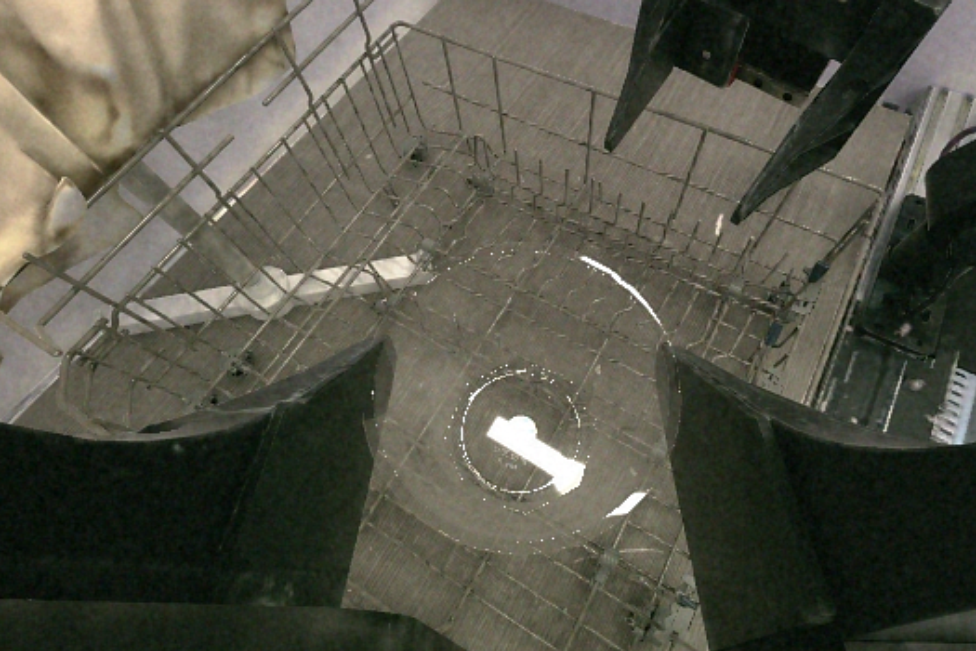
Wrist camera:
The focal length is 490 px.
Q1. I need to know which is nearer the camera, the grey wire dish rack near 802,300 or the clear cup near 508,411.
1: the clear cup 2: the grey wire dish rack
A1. 1: the clear cup

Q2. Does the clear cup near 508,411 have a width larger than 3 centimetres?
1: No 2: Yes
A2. 2: Yes

